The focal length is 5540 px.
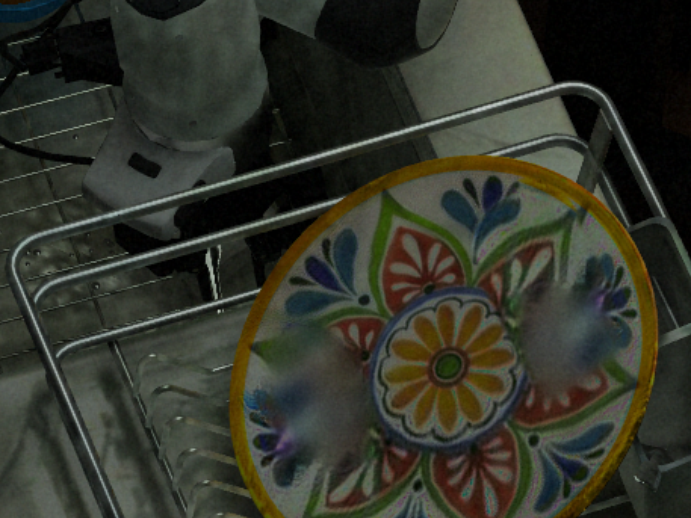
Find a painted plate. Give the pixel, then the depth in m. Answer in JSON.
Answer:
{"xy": [427, 366], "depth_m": 3.218}

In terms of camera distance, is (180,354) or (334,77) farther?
(334,77)

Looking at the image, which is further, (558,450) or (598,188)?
(598,188)

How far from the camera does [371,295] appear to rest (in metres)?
3.25

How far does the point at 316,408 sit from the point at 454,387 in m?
0.09

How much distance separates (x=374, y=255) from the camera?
325.9 cm

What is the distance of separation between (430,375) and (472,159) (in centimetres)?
13.4

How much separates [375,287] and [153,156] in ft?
0.59

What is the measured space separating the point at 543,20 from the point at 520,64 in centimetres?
118.0

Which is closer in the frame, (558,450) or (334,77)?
(558,450)

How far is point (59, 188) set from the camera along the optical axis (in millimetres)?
3695

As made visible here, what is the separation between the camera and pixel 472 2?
11.399 feet

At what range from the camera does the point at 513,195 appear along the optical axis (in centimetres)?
323.4

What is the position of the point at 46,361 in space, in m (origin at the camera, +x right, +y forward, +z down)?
(-0.171, 3.159, 0.059)

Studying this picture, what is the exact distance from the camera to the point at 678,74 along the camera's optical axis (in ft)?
15.06

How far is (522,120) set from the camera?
3.42m

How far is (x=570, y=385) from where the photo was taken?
125.05 inches

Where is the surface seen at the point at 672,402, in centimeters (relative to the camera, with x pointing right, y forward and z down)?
(19.0, 321.4, 8.3)
